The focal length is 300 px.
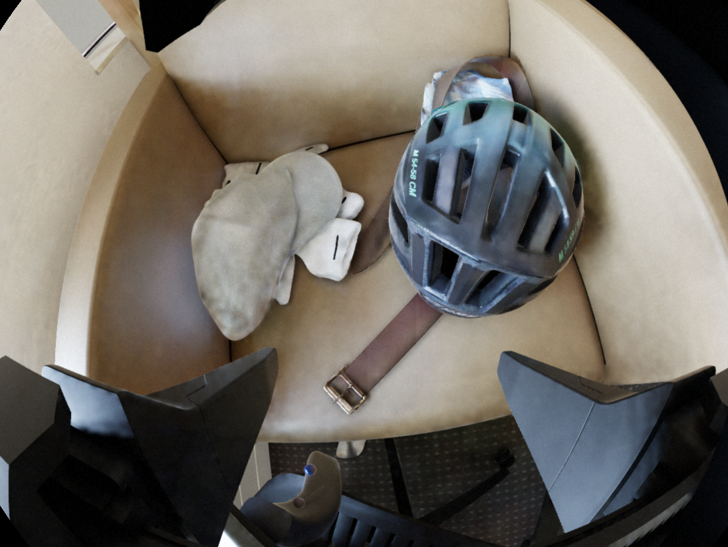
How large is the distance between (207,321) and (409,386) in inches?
11.62

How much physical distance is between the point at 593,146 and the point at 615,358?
27.7 cm

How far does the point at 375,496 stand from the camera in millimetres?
701

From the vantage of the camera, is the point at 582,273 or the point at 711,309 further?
the point at 582,273

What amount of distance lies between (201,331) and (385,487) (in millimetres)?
675

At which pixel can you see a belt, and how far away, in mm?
[359,372], 359 mm

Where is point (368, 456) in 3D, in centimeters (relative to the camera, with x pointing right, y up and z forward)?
(1.1, -51.4, 74.6)

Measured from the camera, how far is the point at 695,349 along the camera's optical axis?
0.501ft

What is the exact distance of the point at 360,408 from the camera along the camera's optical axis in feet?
1.160

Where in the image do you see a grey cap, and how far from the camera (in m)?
(276, 205), 0.383 m

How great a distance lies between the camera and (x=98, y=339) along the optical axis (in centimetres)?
21.3

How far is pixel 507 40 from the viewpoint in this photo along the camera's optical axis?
1.165 ft

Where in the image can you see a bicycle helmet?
(538, 247)

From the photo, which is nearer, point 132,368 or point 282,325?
point 132,368

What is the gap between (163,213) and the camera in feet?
1.116

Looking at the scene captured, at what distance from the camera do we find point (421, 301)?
1.197 feet

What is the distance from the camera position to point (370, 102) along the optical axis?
1.499 ft

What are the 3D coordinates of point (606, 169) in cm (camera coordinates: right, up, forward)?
(28.0, 12.0, 25.8)

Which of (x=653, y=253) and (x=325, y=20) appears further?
(x=325, y=20)

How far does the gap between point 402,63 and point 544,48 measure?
21.6 centimetres
